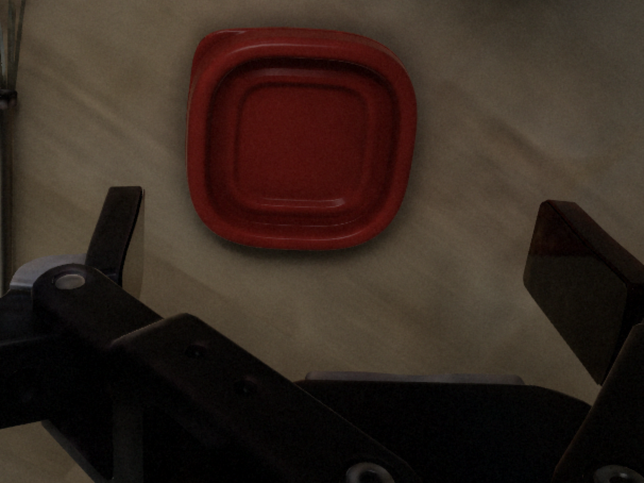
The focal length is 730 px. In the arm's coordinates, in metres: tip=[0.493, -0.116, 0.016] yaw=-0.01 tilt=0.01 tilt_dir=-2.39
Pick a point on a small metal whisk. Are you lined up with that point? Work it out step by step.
Small metal whisk: pixel (1, 236)
Going straight down, the gripper lands at: (306, 135)
Offset right in the picture ≈ -0.093 m
Offset up in the picture ≈ -0.038 m
Picture right, in the arm's axes = (cos(yaw), sin(yaw)) = (cos(-0.01), sin(-0.01)) = (1.000, -0.010)
Picture up, in the arm's axes = (-sin(yaw), cos(yaw)) = (0.010, 1.000)
Move = offset right * picture right + offset up * picture up = -0.093 * (1.000, -0.010) + (-0.038) * (0.010, 1.000) = (-0.093, -0.037) m
Goal = tip + move = (0.493, -0.116) + (-0.093, -0.037) = (0.400, -0.153) m
Length of the move = sqrt((-0.093)^2 + (-0.037)^2) = 0.100 m
Lined up (within 0.02 m)? 0.100 >= 0.02, so no
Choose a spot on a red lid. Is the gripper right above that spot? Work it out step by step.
Red lid: pixel (268, 152)
Going straight down, the gripper lands at: (306, 135)
Offset right in the picture ≈ -0.011 m
Offset up in the picture ≈ -0.006 m
Picture right, in the arm's axes = (cos(yaw), sin(yaw)) = (cos(-0.01), sin(-0.01)) = (1.000, -0.010)
Picture up, in the arm's axes = (-sin(yaw), cos(yaw)) = (0.010, 1.000)
Move = offset right * picture right + offset up * picture up = -0.011 * (1.000, -0.010) + (-0.006) * (0.010, 1.000) = (-0.011, -0.006) m
Goal = tip + move = (0.493, -0.116) + (-0.011, -0.006) = (0.482, -0.122) m
Length of the move = sqrt((-0.011)^2 + (-0.006)^2) = 0.013 m
Lined up (within 0.02 m)? 0.013 < 0.02, so yes
